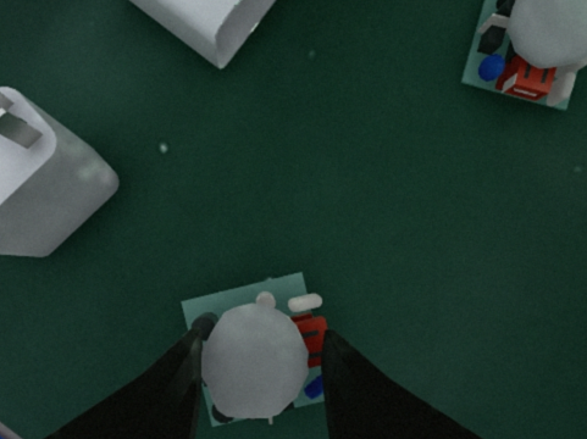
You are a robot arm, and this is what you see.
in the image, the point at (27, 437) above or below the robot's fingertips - below
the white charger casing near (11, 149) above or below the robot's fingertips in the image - above
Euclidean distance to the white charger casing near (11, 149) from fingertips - 9.5 centimeters
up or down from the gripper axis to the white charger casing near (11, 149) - up
